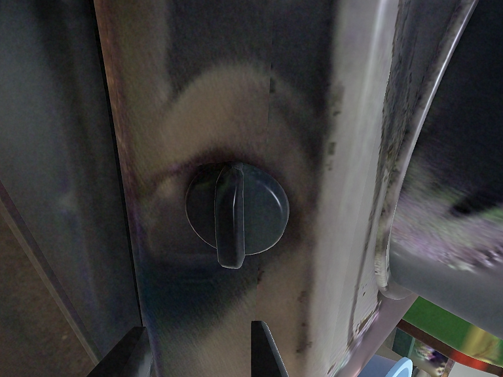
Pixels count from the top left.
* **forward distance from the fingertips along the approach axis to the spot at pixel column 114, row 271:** 4 inches
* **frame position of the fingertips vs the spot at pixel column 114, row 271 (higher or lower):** Lower
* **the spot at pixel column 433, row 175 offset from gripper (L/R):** Right: 4 inches
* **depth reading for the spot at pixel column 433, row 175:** 7 inches
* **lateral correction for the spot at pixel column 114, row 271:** Left
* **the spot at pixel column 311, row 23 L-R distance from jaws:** Right: 1 inch
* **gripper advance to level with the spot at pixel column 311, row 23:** 2 inches
